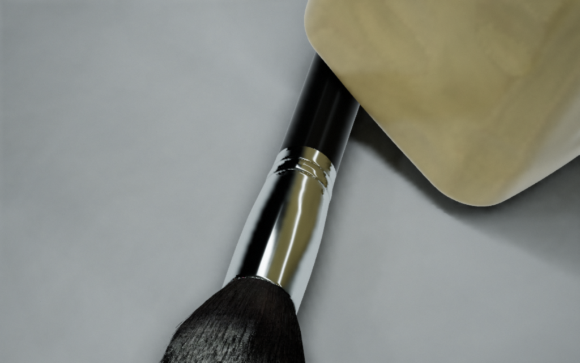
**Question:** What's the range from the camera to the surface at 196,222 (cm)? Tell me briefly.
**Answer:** 60.7 centimetres or so.

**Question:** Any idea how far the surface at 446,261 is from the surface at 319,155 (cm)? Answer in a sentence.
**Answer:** It comes to 4.3 centimetres.

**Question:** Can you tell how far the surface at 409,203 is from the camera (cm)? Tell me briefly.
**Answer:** Estimated at 61.4 centimetres.

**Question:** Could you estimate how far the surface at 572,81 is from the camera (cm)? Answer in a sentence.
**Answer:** That's 54.7 centimetres.

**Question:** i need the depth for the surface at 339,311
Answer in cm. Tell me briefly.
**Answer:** 58.8 centimetres.

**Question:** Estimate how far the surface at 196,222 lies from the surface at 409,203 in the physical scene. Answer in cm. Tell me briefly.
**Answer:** Roughly 5.7 centimetres in a straight line.

